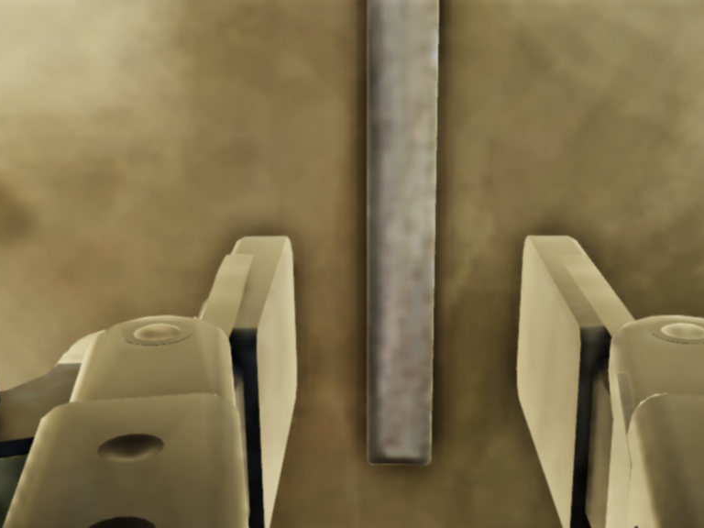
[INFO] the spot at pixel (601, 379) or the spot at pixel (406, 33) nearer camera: The spot at pixel (601, 379)
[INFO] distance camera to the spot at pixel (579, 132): 0.132m
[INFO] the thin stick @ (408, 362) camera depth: 0.134m
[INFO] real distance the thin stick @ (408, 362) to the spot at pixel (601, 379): 0.048m
